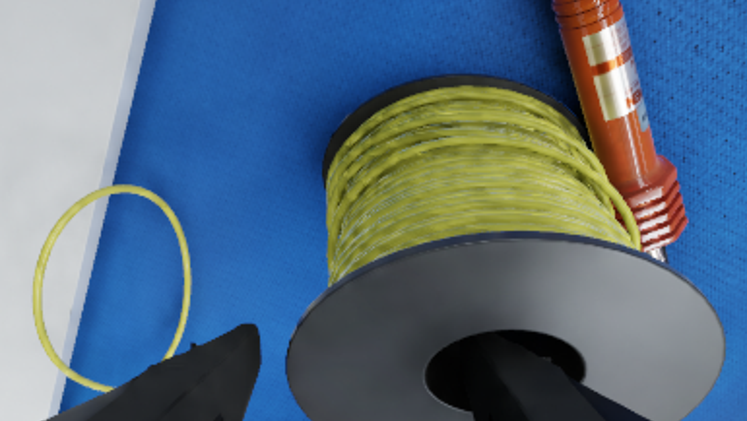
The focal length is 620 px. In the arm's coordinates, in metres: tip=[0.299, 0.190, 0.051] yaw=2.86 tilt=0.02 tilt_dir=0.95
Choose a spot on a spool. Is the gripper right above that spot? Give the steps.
Spool: pixel (425, 196)
Where the gripper would land: (371, 167)
Error right in the picture ≈ 0.014 m
Error up in the picture ≈ 0.024 m (measured in the arm's xy plane; from this camera angle, the point appears below the landing spot)
Picture right, in the arm's axes = (cos(yaw), sin(yaw)) = (cos(2.86), sin(2.86)) = (-0.961, 0.278)
Picture up, in the arm's axes = (-sin(yaw), cos(yaw)) = (-0.278, -0.961)
Move = error right × picture right + error up × picture up = 0.014 × (-0.961, 0.278) + 0.024 × (-0.278, -0.961) = (-0.020, -0.019) m
New position = tip + move = (0.299, 0.190) + (-0.020, -0.019) = (0.279, 0.171) m
Length of the move = √((-0.020)² + (-0.019)²) = 0.028 m
Lined up (within 0.02 m)? 0.028 ≥ 0.02, so no
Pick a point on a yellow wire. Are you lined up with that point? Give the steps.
Yellow wire: pixel (35, 307)
Where the gripper would land: (371, 167)
Error right in the picture ≈ -0.097 m
Error up in the picture ≈ -0.022 m
Picture right, in the arm's axes = (cos(yaw), sin(yaw)) = (cos(2.86), sin(2.86)) = (-0.961, 0.278)
Picture up, in the arm's axes = (-sin(yaw), cos(yaw)) = (-0.278, -0.961)
Move = error right × picture right + error up × picture up = -0.097 × (-0.961, 0.278) + (-0.022) × (-0.278, -0.961) = (0.099, -0.006) m
New position = tip + move = (0.299, 0.190) + (0.099, -0.006) = (0.398, 0.184) m
Length of the move = √(0.099² + (-0.006)²) = 0.099 m
Lined up (within 0.02 m)? 0.099 ≥ 0.02, so no
